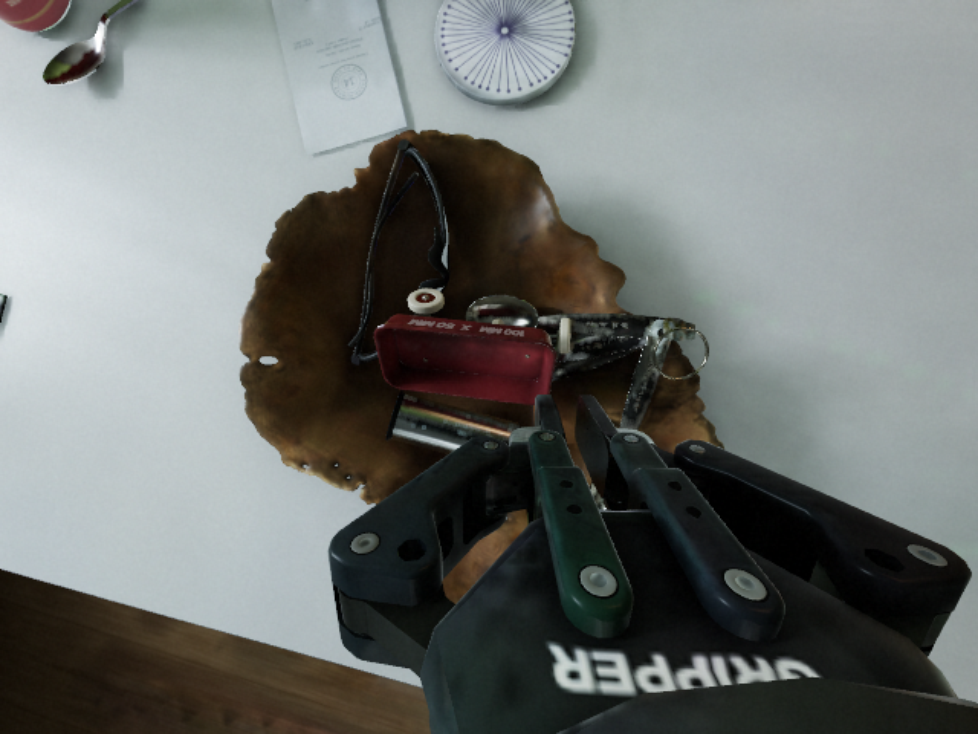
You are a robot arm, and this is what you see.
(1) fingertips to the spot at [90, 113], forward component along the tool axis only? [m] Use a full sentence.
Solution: The gripper's remaining advance to be level with the spot at [90, 113] is 0.19m.
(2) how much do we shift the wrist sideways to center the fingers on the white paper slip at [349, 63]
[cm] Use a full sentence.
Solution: Measured left/right from the fingertips, the white paper slip at [349, 63] sits 14cm left.
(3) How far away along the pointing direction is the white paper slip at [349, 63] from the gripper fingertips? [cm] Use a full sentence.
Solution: The axial distance from the jaws to the white paper slip at [349, 63] is 19cm.
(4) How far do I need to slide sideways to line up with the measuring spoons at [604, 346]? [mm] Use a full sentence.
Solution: The lateral move that lines the hand up with the measuring spoons at [604, 346] is 36mm right.
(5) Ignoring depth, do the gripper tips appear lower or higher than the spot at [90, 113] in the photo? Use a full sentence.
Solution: In the photo, the gripper tips appear lower than the spot at [90, 113].
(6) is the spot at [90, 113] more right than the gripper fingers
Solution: no
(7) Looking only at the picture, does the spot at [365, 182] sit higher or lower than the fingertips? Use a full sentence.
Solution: In the picture, the spot at [365, 182] appears higher than the fingertips.
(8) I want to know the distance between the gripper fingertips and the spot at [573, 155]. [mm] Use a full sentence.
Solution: The spot at [573, 155] is located 211mm from the end effector's fingertips.
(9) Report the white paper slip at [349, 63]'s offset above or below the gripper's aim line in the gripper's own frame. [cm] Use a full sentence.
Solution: The TCP, moving up or down in the tool frame to center on the white paper slip at [349, 63], needs to go 20cm up.
